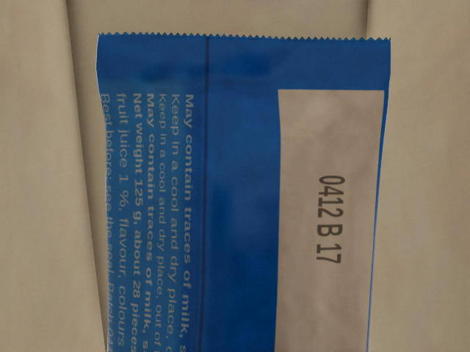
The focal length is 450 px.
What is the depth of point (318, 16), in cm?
17.0
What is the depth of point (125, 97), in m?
0.086
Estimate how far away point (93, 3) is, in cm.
16.6
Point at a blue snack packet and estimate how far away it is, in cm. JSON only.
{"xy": [214, 219], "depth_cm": 7.9}
